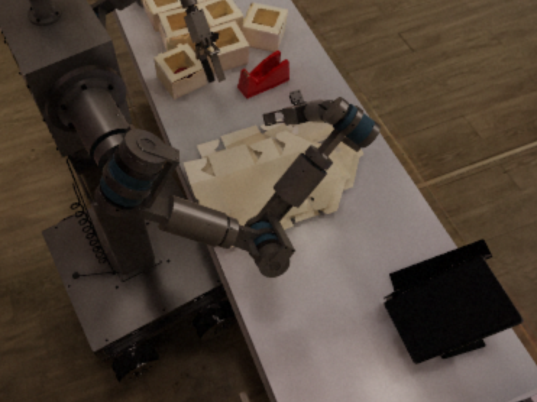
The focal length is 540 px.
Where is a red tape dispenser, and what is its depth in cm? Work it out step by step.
Location: (268, 70)
Endpoints: (238, 89), (289, 62)
Size in pixels = √((289 - 238)² + (89 - 62)²) = 58 px
True size ≈ 18.7 cm
Depth = focal length × true size / size in pixels = 540 × 18.7 / 58 = 174.1 cm
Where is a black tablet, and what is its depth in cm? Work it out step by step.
Location: (445, 295)
Endpoints: (396, 329), (498, 280)
Size in pixels = √((498 - 396)² + (329 - 280)²) = 113 px
True size ≈ 25.6 cm
Depth = focal length × true size / size in pixels = 540 × 25.6 / 113 = 122.3 cm
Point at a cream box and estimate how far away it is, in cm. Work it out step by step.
Location: (172, 60)
Endpoints: (169, 50), (190, 92)
Size in pixels = √((190 - 169)² + (92 - 50)²) = 47 px
True size ≈ 15.6 cm
Depth = focal length × true size / size in pixels = 540 × 15.6 / 47 = 179.2 cm
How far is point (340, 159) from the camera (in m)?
1.667
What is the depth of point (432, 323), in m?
1.259
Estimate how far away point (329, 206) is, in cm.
157.7
